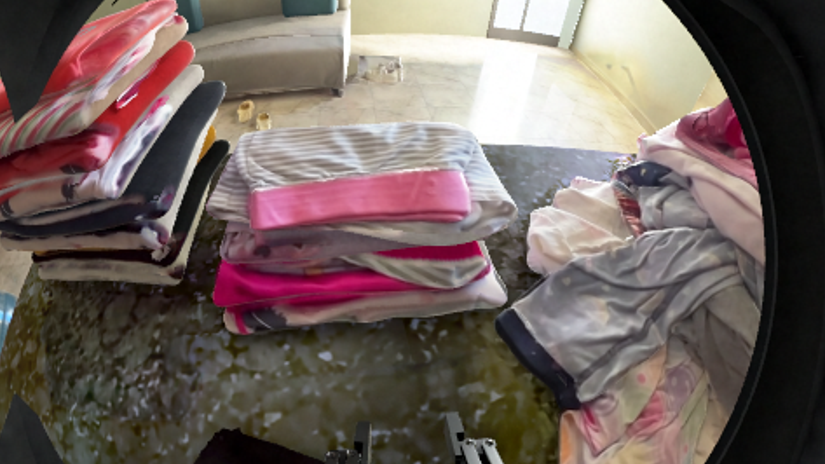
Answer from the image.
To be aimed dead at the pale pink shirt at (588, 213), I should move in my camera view up.
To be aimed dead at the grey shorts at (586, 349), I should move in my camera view up.
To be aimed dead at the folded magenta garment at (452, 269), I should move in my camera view up.
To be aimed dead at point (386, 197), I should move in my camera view up.
